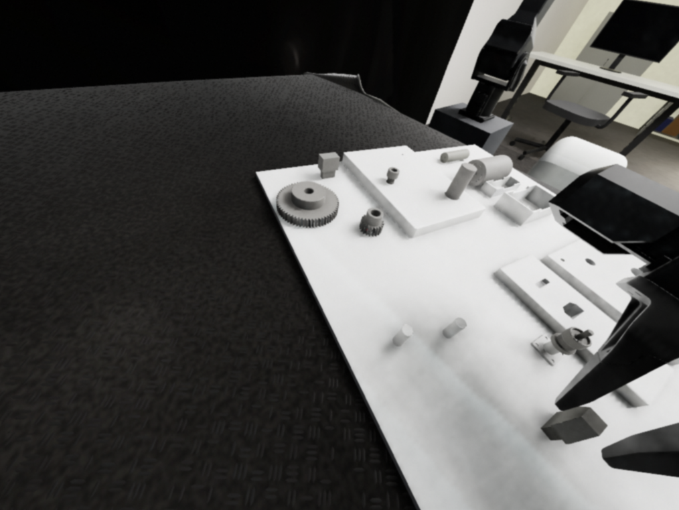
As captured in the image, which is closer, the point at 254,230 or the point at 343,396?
the point at 343,396

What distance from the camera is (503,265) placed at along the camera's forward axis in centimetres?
22.6

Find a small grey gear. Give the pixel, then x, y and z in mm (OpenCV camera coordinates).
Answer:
[367, 226], at (26, -26, 221)

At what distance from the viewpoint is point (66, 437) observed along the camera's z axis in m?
0.113

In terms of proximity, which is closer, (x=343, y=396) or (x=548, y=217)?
(x=343, y=396)

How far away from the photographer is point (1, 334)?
137 mm

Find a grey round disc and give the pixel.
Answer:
[311,200]

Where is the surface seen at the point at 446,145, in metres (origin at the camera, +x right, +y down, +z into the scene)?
(0.190, -0.193, 0.417)

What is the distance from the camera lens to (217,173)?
0.269 meters

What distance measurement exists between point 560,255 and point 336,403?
25.7 centimetres

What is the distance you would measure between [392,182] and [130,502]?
0.971ft

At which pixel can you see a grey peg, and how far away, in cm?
(453,193), 26.0 cm

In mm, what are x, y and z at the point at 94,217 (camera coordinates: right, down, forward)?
(-214, -32, 202)

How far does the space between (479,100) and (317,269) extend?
57.1cm

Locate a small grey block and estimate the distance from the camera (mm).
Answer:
[566, 425], 127 mm

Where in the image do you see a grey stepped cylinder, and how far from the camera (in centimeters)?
(564, 342), 15.8 centimeters

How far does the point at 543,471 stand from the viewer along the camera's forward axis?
126 millimetres

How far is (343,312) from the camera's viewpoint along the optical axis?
0.170 m

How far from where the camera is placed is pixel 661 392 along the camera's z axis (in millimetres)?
165

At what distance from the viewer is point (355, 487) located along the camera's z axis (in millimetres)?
117

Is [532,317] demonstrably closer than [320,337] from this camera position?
No

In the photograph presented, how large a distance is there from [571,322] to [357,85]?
1.948ft
